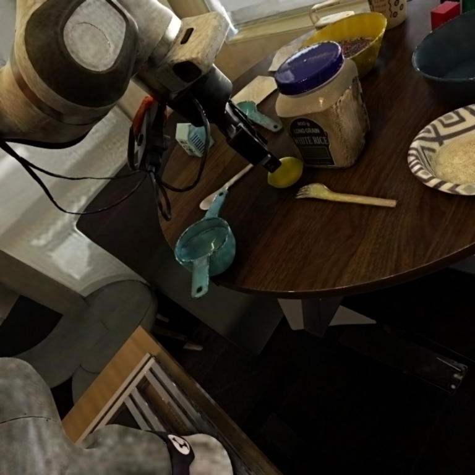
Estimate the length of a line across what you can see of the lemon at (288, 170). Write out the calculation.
Real size ≈ 5.6 cm
Endpoints: (274, 186), (298, 159)
Size in pixels = √((298 - 274)² + (186 - 159)²) = 36 px
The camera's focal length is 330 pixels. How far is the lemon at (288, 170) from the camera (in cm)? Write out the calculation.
Distance from the camera = focal length · real size / size in pixels = 330 · 5.6 / 36 = 51.3 cm
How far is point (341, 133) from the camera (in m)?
0.454
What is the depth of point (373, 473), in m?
1.113
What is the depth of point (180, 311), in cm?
197.4
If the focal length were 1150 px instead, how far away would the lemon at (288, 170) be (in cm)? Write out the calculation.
Distance from the camera = focal length · real size / size in pixels = 1150 · 5.6 / 36 = 178.9 cm
